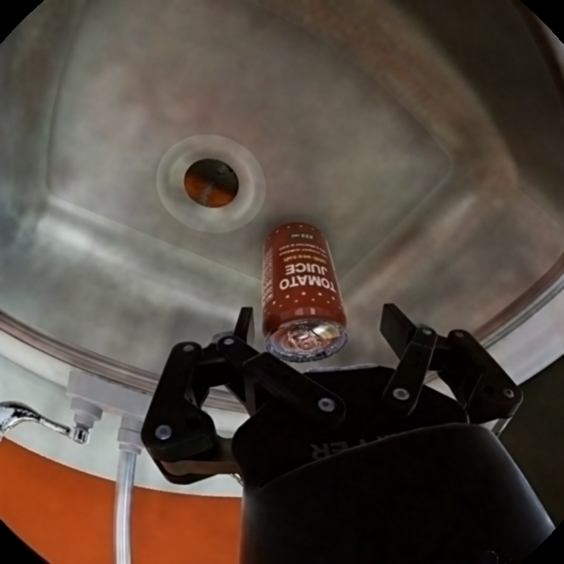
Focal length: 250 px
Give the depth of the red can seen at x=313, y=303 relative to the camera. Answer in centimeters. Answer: Its depth is about 14.6 centimeters.
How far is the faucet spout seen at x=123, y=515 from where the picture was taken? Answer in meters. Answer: 0.125 meters or so.
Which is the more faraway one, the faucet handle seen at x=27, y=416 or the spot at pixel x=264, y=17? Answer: Farther: the faucet handle seen at x=27, y=416
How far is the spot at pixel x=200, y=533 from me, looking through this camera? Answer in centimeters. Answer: Its depth is about 21.0 centimeters.
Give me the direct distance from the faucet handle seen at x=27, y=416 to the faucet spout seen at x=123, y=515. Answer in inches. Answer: That's roughly 4.9 inches.
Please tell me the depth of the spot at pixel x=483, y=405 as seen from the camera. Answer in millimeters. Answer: Around 66 millimeters.
